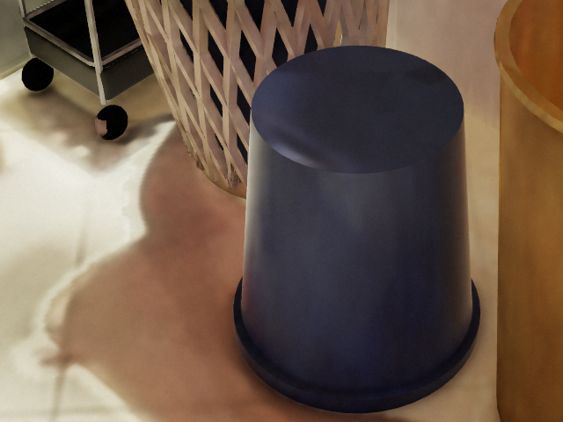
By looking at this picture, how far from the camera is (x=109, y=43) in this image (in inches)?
67.00

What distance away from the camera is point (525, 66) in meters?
1.09

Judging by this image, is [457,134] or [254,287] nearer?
[457,134]

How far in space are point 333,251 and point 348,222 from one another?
3.8 centimetres

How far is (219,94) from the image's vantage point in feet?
4.50

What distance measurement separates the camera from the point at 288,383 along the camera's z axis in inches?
50.98

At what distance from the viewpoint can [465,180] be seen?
1.23 m

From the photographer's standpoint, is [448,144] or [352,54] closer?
[448,144]

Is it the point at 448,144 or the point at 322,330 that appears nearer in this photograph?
the point at 448,144

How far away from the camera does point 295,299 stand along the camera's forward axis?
4.043ft

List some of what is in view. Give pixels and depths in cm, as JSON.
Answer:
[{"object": "dark blue bucket", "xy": [344, 140], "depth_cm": 115.4}]

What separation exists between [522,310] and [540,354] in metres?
0.04

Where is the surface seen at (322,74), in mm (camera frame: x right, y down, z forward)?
(41, -138, 1235)

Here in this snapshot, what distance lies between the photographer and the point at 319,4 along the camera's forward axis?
133.7 centimetres

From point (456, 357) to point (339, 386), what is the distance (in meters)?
0.13

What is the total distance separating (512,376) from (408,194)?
20.9 cm

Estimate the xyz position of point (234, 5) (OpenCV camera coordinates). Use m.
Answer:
(-0.048, -0.210, 1.250)

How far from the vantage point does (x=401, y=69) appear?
1.24 m
